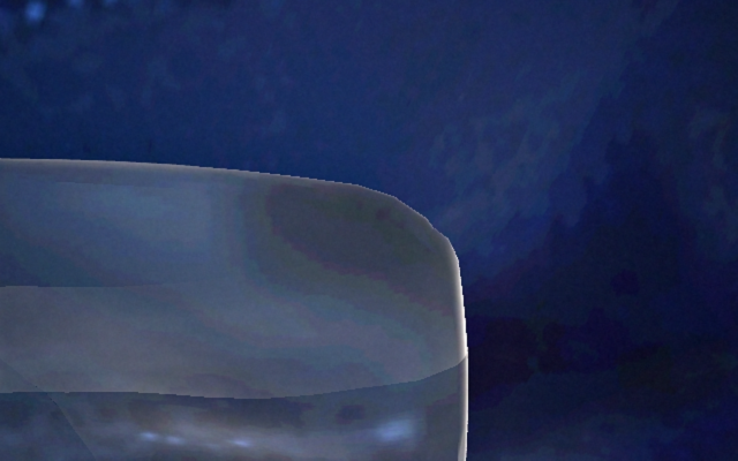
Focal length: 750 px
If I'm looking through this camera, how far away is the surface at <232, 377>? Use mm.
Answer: 124
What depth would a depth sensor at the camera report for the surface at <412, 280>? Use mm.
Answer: 103
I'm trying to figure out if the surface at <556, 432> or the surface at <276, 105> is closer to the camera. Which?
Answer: surface at <276, 105>
